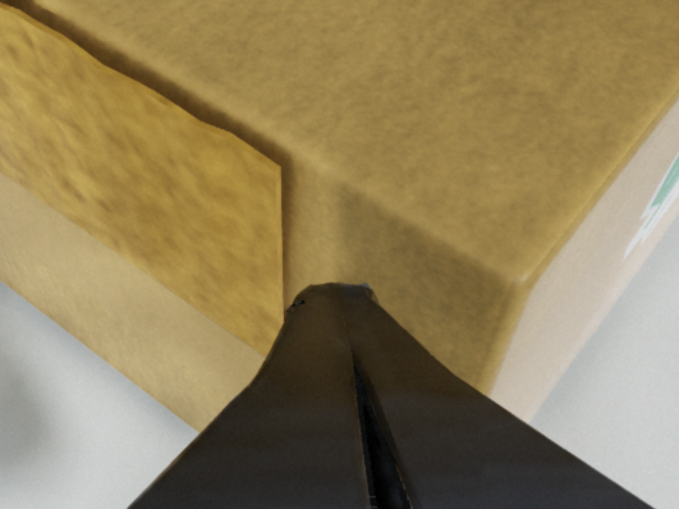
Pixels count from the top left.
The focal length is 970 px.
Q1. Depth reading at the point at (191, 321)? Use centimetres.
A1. That's 17.0 centimeters.

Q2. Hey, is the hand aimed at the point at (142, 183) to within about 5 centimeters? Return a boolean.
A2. True

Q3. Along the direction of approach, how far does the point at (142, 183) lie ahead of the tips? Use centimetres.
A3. About 3.6 centimeters along the axis.

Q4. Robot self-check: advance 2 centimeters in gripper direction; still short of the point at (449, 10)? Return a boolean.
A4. True

